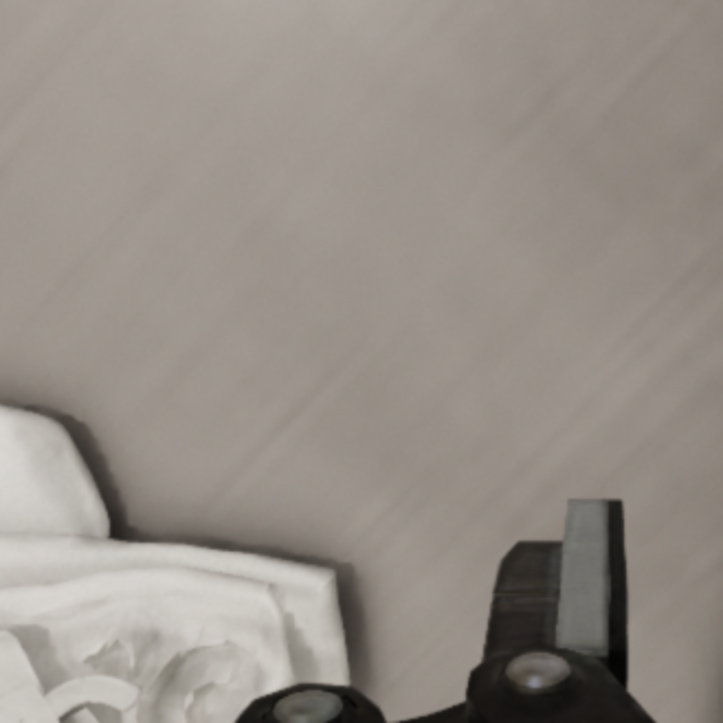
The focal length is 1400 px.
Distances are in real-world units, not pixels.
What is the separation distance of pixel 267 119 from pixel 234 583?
76 millimetres

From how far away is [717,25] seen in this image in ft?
0.695

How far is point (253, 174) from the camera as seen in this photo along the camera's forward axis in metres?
0.231

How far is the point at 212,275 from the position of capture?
0.237 m

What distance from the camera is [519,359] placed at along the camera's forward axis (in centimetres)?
23.3

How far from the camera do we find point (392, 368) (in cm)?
23.7

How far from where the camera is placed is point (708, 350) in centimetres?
22.7

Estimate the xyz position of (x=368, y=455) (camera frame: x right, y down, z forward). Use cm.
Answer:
(0.1, 1.6, 24.3)

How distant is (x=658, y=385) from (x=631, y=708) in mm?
127

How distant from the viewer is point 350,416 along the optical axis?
24.1 cm

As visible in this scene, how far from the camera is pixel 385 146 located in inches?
8.90

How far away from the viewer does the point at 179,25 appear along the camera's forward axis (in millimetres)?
226

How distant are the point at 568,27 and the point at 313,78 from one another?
41mm

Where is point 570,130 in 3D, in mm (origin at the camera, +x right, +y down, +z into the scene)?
(33, -36, 220)

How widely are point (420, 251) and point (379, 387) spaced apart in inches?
0.98

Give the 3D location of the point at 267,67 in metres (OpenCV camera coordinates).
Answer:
(-0.014, -0.046, 0.225)

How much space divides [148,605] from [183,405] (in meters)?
0.034
